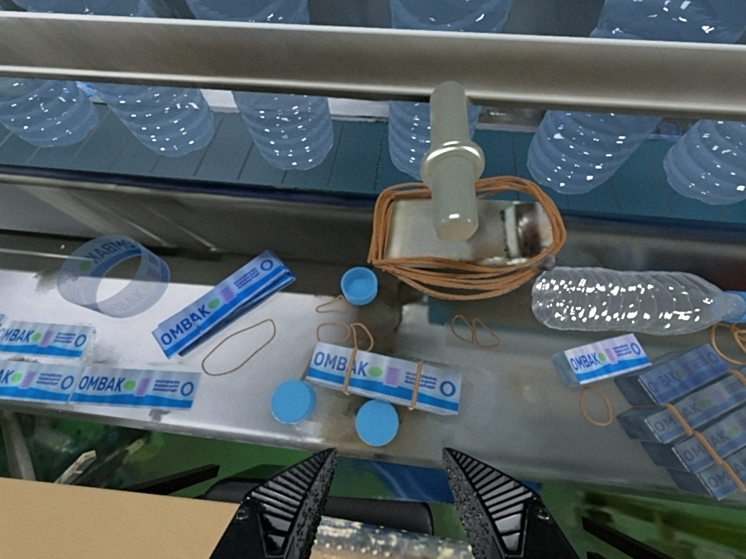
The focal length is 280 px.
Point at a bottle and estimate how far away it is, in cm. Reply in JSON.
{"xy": [634, 304], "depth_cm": 21.3}
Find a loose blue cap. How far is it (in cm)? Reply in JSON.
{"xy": [371, 425], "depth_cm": 21.2}
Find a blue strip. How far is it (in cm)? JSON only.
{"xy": [132, 302], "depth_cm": 25.3}
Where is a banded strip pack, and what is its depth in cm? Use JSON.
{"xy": [367, 377], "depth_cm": 21.0}
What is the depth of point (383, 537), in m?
0.293
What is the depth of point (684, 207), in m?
0.215
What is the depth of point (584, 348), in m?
0.225
